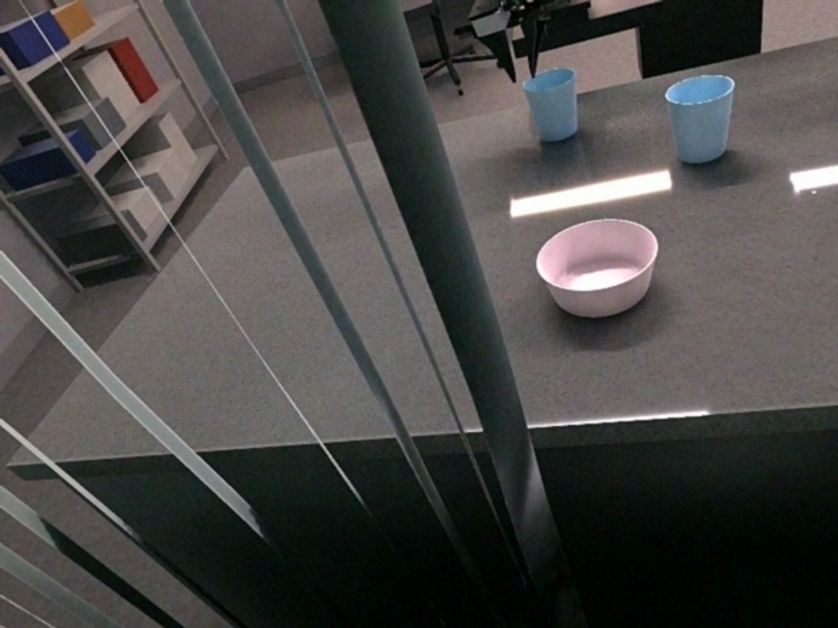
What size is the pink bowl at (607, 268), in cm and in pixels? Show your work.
Actual span ≈ 11.9 cm
Edges: (551, 291), (655, 239)
Span in pixels = sqrt((655 - 551)^2 + (291 - 239)^2) = 116 px
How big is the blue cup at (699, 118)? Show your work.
Actual span ≈ 10.8 cm
Edges: (699, 76), (699, 162)
Span in pixels = 162 - 76 = 86 px
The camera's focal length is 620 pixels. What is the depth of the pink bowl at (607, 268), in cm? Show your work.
Distance = focal length * actual span / span in pixels = 620 * 11.9 / 116 = 63.6 cm
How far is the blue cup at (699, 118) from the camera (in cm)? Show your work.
Distance = focal length * actual span / span in pixels = 620 * 10.8 / 86 = 77.9 cm
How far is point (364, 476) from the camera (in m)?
0.673
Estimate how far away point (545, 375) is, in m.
0.594
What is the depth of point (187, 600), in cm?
149.8
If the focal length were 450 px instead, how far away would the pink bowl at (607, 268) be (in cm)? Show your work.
Distance = focal length * actual span / span in pixels = 450 * 11.9 / 116 = 46.2 cm
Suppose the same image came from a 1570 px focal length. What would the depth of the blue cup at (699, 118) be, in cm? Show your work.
Distance = focal length * actual span / span in pixels = 1570 * 10.8 / 86 = 197.2 cm
